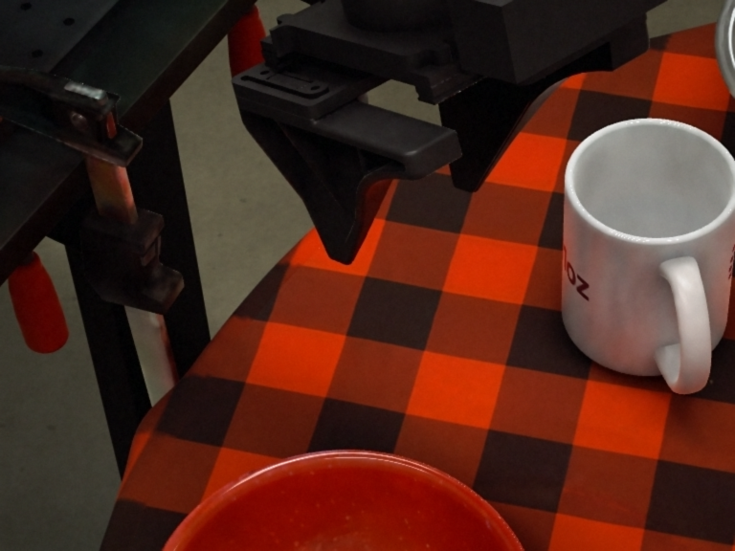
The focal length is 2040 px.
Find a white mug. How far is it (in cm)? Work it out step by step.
Location: (653, 209)
Edges: (645, 375), (652, 118)
Size in pixels = sqrt((652 - 645)^2 + (375 - 118)^2) = 257 px
Real size ≈ 12.3 cm
Depth = focal length * real size / size in pixels = 2040 * 12.3 / 257 = 97.6 cm
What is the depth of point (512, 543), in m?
0.859
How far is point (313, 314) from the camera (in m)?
1.026
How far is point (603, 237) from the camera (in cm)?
92.6
